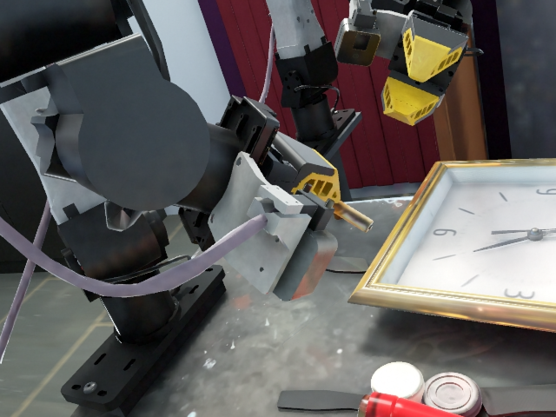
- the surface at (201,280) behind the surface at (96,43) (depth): 29 cm.
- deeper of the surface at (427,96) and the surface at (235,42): The surface at (235,42).
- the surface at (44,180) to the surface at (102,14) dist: 22 cm.
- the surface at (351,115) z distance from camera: 92 cm.
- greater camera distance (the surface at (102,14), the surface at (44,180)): The surface at (44,180).
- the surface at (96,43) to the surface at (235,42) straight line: 198 cm.
